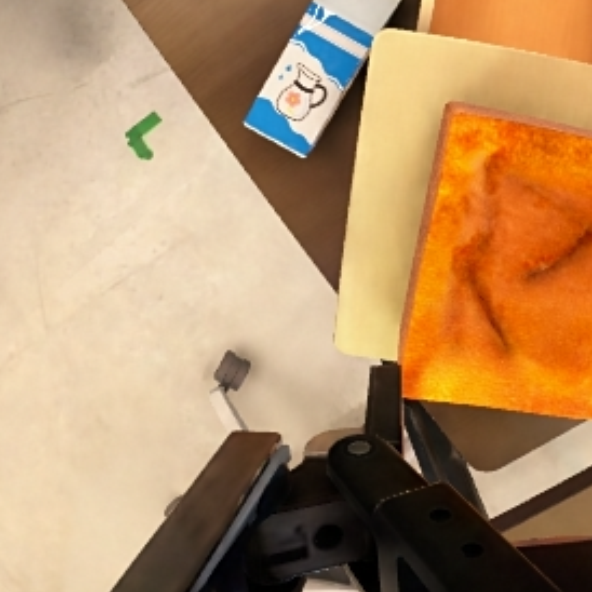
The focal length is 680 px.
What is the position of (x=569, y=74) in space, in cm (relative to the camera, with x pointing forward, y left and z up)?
(25.9, -11.1, 9.5)

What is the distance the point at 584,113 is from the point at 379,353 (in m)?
0.14

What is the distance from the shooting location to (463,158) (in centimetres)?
21.8

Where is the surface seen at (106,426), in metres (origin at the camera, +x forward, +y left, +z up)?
(1.378, 0.401, -0.265)

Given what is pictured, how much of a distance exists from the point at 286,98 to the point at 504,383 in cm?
19.2

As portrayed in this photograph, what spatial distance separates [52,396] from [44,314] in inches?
7.23

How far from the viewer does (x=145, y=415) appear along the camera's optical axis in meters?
1.35

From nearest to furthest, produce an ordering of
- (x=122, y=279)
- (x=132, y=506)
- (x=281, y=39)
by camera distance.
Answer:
(x=281, y=39) < (x=122, y=279) < (x=132, y=506)

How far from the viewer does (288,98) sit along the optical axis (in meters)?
0.35

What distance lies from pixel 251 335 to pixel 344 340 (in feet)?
3.06

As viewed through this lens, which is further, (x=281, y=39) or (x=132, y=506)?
(x=132, y=506)

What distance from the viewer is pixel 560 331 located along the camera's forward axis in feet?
0.78

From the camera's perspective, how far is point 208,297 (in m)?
1.23

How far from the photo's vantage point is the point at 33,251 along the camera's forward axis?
1.27 m

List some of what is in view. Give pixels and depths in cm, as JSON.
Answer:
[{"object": "orange block", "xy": [571, 307], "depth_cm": 23.1}]

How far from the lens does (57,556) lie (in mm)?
1554

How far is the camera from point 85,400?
1365 millimetres
